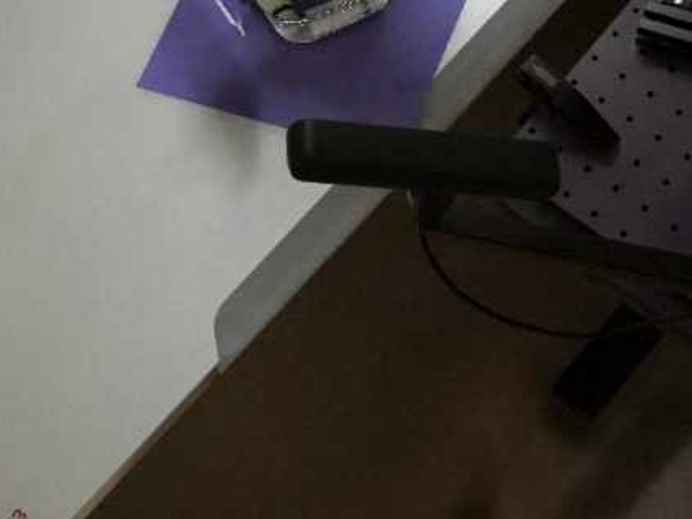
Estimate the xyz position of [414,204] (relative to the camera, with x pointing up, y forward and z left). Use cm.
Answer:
(3.5, 98.6, -4.4)

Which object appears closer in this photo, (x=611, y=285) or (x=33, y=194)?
(x=611, y=285)

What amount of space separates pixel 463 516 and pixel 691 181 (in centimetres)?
78.5

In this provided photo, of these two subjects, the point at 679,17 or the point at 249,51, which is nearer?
the point at 679,17

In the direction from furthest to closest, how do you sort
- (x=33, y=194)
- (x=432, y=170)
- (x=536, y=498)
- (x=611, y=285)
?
(x=536, y=498) → (x=33, y=194) → (x=611, y=285) → (x=432, y=170)

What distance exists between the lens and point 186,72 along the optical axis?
1439mm

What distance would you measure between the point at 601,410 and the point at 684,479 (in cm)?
13.4

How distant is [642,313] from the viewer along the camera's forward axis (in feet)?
4.299

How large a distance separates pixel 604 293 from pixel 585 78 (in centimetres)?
75.3

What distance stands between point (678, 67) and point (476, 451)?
2.577 ft

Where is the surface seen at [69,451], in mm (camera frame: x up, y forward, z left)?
(-164, 1310, 236)

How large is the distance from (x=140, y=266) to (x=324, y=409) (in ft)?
2.392

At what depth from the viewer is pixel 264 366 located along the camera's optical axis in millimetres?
2087

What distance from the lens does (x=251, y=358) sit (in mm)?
2094

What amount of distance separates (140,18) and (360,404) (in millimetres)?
752

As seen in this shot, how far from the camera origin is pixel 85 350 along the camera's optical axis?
1.344 meters

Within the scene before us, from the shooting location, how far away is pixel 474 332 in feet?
6.804

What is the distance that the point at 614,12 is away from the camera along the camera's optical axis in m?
2.238

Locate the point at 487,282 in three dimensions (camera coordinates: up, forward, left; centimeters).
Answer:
(-3.1, 209.9, -19.2)

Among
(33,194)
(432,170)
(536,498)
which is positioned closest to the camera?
(432,170)

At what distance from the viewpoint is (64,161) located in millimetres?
1419

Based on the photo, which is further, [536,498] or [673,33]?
[536,498]

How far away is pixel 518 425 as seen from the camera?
2018 mm
